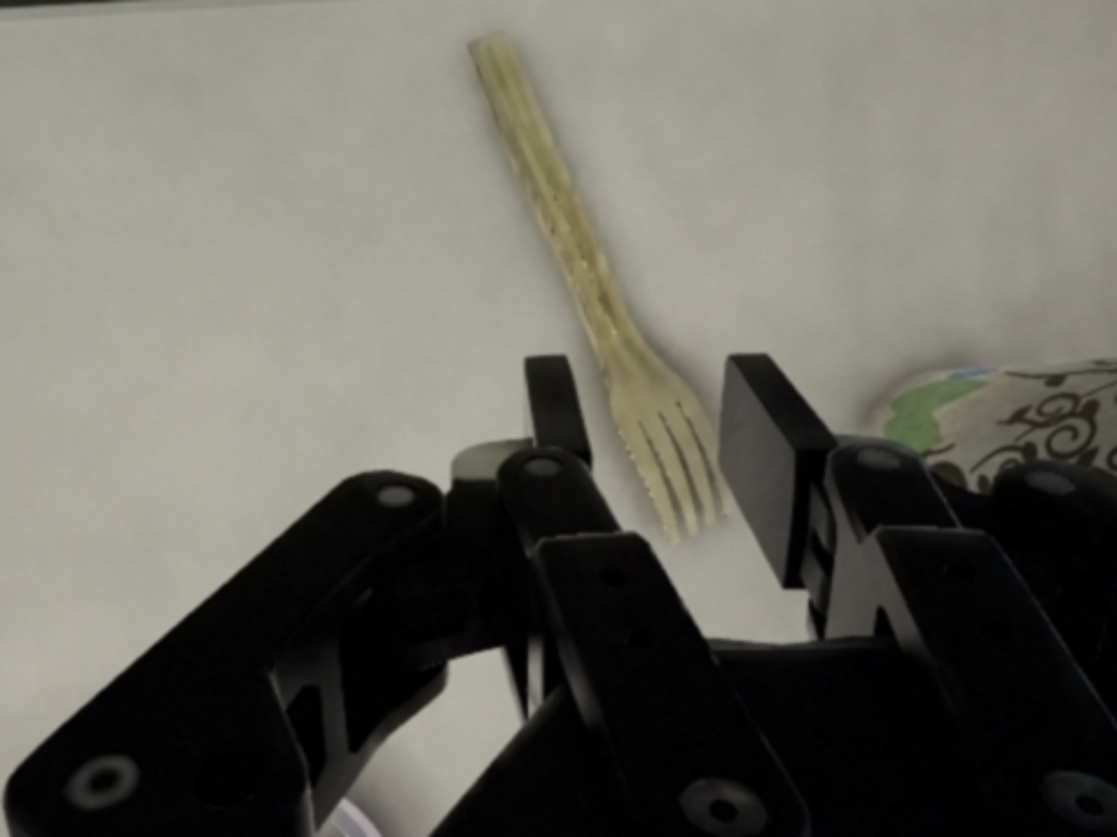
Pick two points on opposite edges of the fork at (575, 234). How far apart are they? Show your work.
Real size ≈ 14.7 cm
Edges: (483, 35), (710, 525)
Size in pixels = √((710 − 483)² + (525 − 35)²) = 540 px
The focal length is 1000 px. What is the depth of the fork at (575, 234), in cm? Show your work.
Depth = focal length × real size ÷ size in pixels = 1000 × 14.7 ÷ 540 = 27.2 cm
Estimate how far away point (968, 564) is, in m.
0.096
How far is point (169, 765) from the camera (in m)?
0.079
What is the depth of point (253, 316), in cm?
25.6
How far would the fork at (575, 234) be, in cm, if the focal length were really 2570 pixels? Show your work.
Depth = focal length × real size ÷ size in pixels = 2570 × 14.7 ÷ 540 = 70.0 cm
